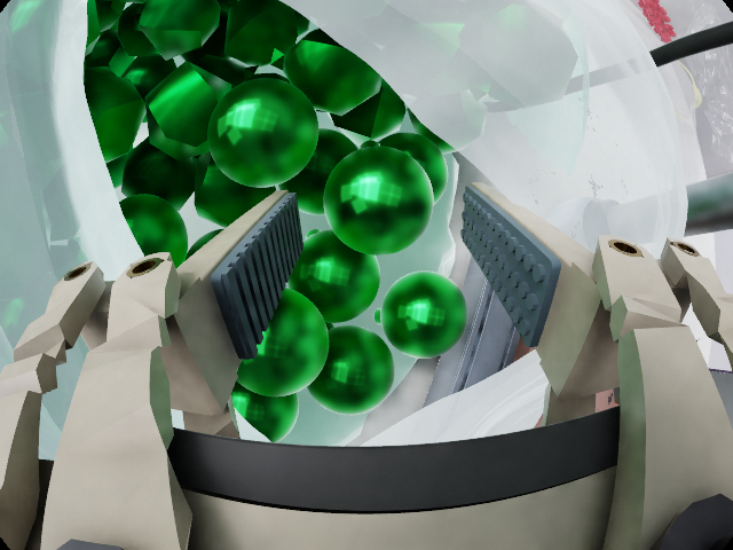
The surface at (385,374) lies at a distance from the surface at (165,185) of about 11.4cm.
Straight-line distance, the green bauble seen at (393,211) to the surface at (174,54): 12.0cm.
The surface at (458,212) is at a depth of 16.1cm.
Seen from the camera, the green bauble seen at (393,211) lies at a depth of 8.9cm.
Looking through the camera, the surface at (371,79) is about 9.5cm away.
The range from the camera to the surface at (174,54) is 9.3cm.
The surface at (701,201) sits 7.6cm from the camera.
